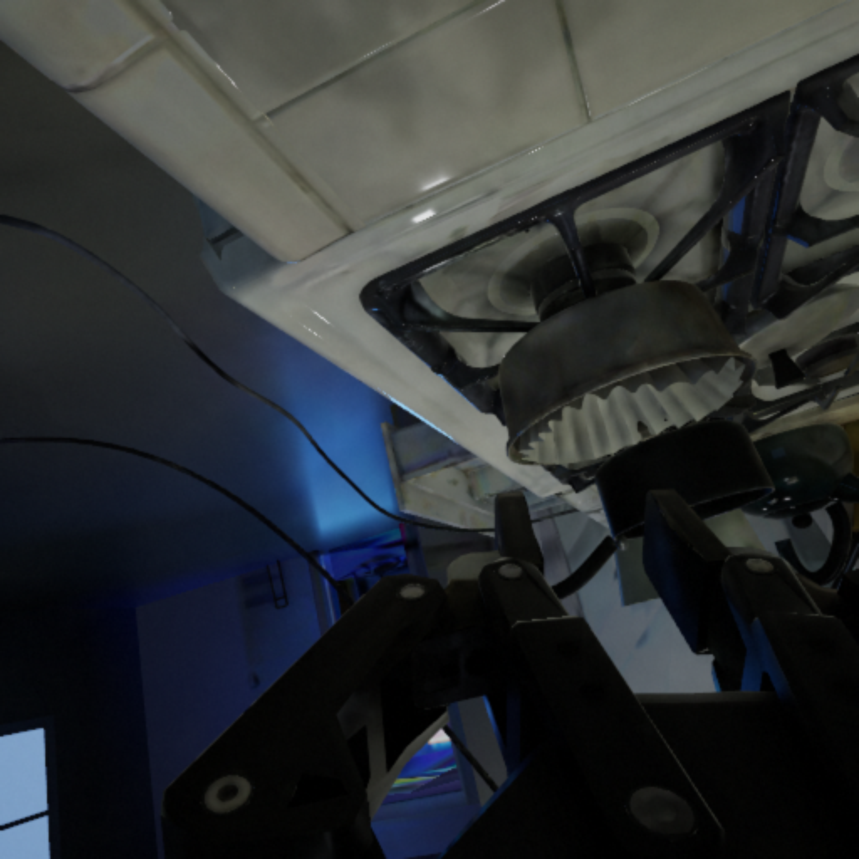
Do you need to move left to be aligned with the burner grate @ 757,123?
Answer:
no
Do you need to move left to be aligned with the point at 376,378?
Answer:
yes
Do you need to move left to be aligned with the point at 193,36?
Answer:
yes
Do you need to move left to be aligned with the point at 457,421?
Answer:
yes
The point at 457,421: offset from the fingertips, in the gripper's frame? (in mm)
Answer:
left: 21 millimeters, down: 104 millimeters, forward: 430 millimeters
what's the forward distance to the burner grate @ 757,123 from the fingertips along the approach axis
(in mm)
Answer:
189 millimeters
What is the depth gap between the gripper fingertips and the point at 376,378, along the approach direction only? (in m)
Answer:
0.305 meters
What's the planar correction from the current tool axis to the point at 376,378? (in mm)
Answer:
left: 81 millimeters, down: 34 millimeters
